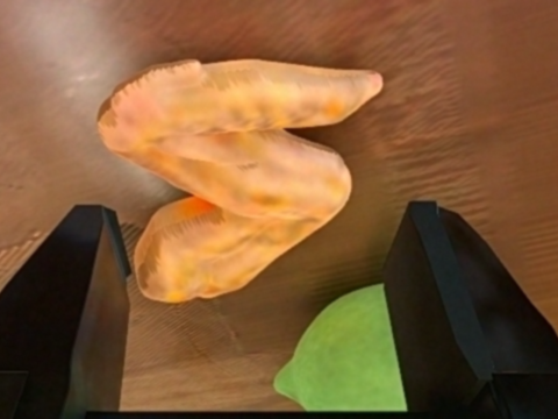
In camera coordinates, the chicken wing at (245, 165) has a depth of 90 mm.
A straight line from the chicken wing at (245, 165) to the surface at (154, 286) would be 39 mm long.
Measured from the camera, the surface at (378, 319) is 121 mm away.
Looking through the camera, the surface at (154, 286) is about 109 mm away.
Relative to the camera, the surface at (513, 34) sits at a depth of 93 mm.
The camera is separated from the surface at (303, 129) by 105 mm.
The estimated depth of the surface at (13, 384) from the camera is 59 mm.
